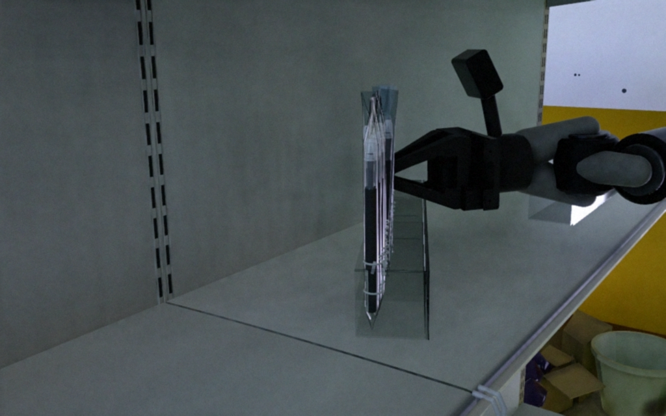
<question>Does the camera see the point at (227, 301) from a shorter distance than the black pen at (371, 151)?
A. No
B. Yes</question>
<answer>A.</answer>
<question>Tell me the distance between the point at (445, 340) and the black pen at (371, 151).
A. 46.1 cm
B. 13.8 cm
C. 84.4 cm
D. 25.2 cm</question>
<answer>B.</answer>
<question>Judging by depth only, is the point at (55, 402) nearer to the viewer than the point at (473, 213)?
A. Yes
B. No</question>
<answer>A.</answer>
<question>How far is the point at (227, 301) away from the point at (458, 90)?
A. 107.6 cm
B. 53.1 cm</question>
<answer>B.</answer>
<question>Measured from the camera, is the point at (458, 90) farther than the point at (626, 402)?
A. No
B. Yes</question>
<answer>A.</answer>
